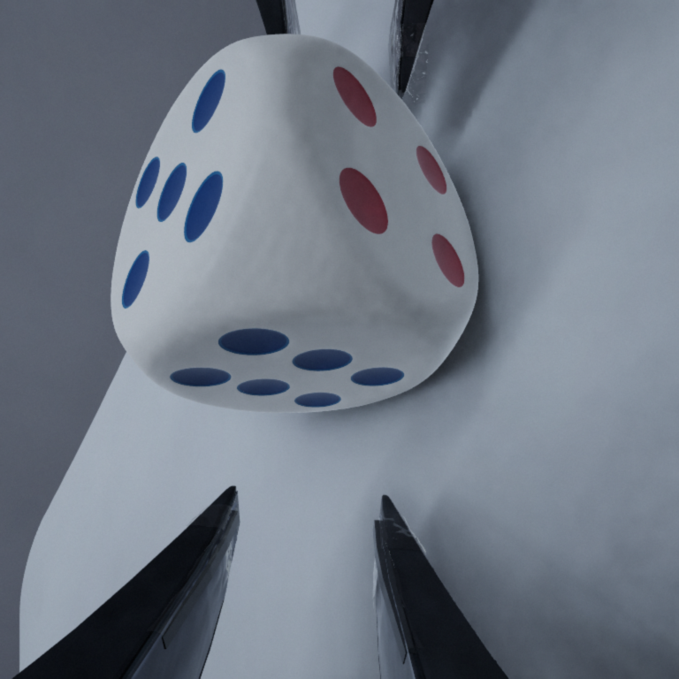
**Question:** Judging by the image, how wide do you think the white die is? In inches, please. Reply in plain English.
**Answer:** Around 4.0 inches, I'd say.

**Question:** How far into the scene is the white die, counting from the camera? In inches, please. Reply in plain English.
**Answer:** Approximately 3.2 inches.

